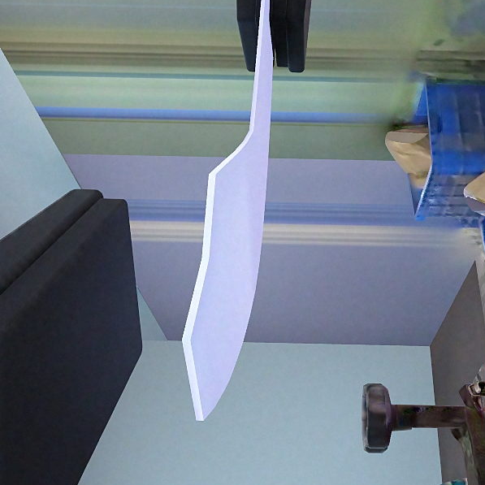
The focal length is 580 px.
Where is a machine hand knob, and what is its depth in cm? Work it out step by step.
Location: (374, 429)
Endpoints: (386, 388), (386, 449)
Size in the image = 449 - 388 = 61 px
Actual size ≈ 3.8 cm
Distance = focal length * actual size / size in the image = 580 * 3.8 / 61 = 36.1 cm
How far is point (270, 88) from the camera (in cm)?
14.3
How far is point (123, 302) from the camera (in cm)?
7.0
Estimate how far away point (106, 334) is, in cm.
6.5
